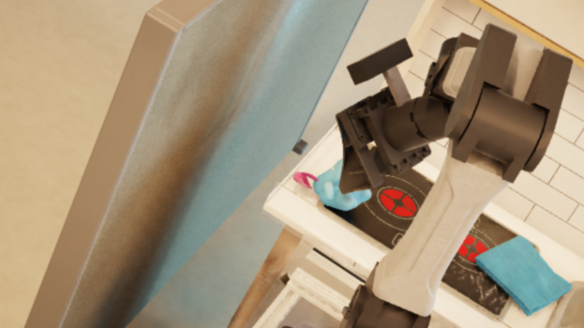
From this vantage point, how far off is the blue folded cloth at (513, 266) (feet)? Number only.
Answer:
6.4
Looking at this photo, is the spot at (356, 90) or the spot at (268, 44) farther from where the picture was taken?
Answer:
spot at (356, 90)
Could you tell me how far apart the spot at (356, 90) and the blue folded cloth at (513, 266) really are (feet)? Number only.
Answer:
4.1
